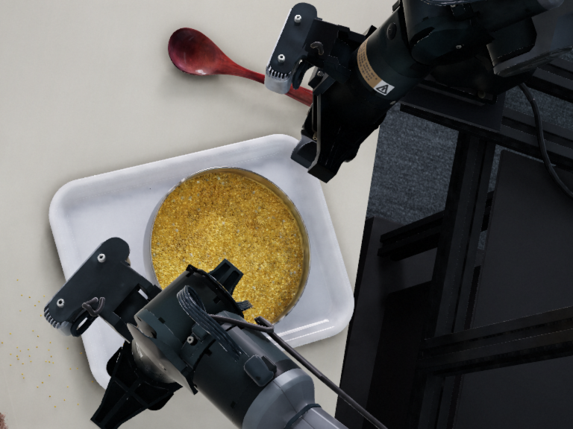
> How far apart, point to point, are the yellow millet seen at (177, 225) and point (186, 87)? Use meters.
0.16 metres
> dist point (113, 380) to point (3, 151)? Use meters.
I'd say 0.27 metres.
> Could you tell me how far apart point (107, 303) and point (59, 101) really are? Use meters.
It comes to 0.29 metres.
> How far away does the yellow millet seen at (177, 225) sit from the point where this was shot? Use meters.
The yellow millet seen at (177, 225) sits about 1.24 metres away.
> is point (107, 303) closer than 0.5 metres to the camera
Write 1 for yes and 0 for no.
0
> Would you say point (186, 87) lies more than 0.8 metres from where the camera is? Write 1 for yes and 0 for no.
1
